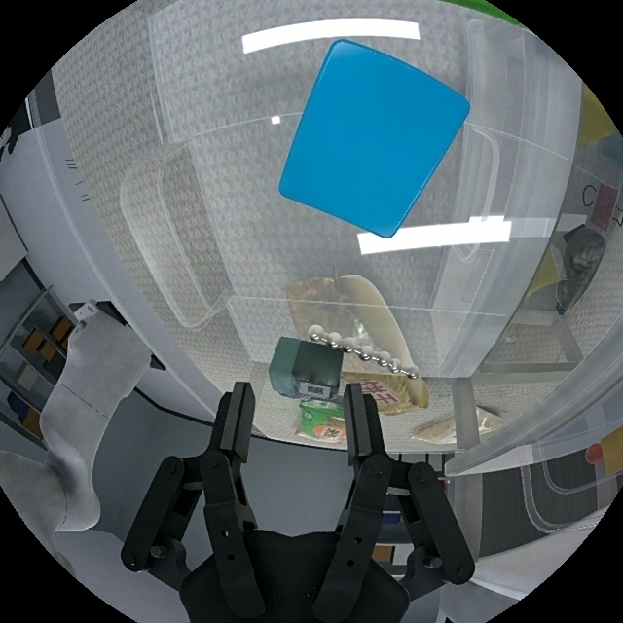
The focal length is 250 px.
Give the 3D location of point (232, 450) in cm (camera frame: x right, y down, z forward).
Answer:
(-3.3, 5.7, 8.6)

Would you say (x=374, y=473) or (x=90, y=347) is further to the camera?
(x=90, y=347)

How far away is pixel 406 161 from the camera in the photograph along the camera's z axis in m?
0.043

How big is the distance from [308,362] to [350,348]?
22 mm

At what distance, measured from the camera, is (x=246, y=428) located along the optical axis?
4.17 inches

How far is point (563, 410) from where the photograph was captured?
0.114 ft

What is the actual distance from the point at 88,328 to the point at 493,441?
0.462 meters

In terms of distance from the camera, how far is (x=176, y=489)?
0.225 ft

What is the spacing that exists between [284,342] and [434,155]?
0.107 meters

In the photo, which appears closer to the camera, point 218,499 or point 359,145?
point 359,145

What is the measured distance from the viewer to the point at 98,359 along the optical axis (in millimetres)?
266

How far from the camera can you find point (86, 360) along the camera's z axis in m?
0.251

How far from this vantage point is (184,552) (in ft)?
0.184

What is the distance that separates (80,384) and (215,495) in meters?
0.340

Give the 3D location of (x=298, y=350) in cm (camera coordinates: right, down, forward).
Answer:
(-0.7, 2.0, 12.3)

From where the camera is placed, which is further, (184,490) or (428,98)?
(184,490)

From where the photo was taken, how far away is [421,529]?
0.062 meters
